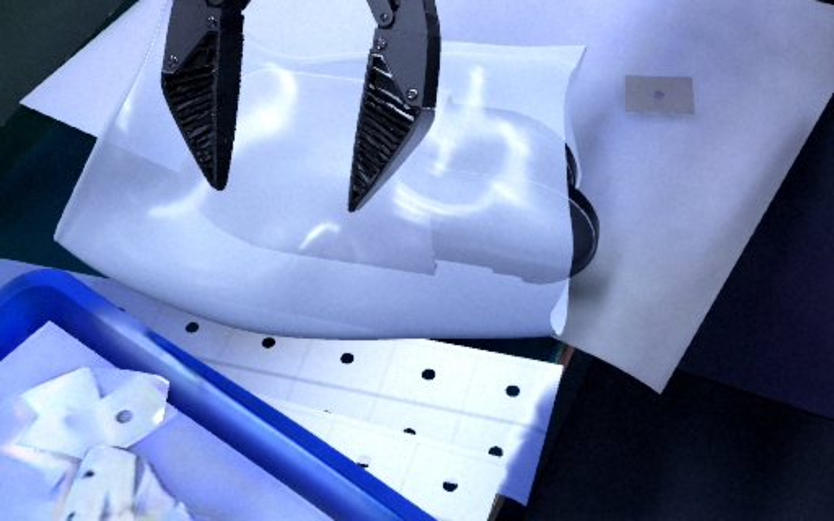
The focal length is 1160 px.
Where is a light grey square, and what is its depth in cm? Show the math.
Location: (642, 88)
Opposite edges: (625, 94), (693, 94)
Size in pixels = 693 - 625 = 68 px
Real size ≈ 4.5 cm
Depth = focal length · real size / size in pixels = 1160 · 4.5 / 68 = 76.8 cm
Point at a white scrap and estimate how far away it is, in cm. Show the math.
Location: (67, 417)
Opposite edges: (27, 406), (161, 420)
Size in pixels = √((161 - 27)² + (420 - 406)²) = 135 px
Real size ≈ 7.6 cm
Depth = focal length · real size / size in pixels = 1160 · 7.6 / 135 = 65.3 cm
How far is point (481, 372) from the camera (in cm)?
65.4
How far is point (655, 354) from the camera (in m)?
0.659
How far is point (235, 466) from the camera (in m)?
0.608
